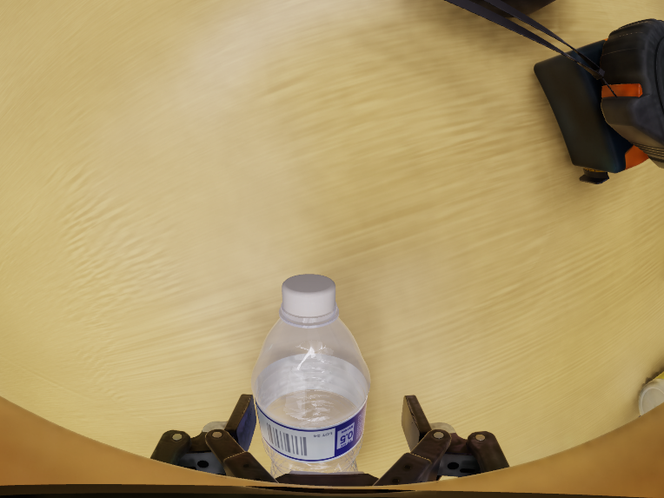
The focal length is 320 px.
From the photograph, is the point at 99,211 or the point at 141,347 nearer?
the point at 99,211

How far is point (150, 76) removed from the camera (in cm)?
14.7

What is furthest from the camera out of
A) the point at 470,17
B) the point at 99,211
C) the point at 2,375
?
the point at 2,375

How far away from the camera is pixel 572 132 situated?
145 mm

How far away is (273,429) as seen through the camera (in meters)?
0.15

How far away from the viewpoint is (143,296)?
0.613 ft

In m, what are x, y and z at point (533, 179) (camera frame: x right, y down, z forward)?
(0.127, -0.044, 0.169)

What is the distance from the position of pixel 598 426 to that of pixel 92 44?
2.045 ft

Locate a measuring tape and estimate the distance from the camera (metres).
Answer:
(628, 77), 0.083 metres

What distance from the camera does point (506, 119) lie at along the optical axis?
0.16 m

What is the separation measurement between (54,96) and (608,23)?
414mm

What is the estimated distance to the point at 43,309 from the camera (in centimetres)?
19.1

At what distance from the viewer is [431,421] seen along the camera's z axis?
0.22 m

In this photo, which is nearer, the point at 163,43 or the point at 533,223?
the point at 163,43

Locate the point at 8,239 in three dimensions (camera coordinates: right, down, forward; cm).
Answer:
(-28.0, -0.8, 17.2)

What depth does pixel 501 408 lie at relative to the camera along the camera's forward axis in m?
0.23

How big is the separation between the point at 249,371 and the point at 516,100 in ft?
0.82

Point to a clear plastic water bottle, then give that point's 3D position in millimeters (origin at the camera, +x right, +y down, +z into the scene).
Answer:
[324, 362], at (-3, 52, 139)

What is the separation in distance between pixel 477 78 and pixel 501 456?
0.631 feet
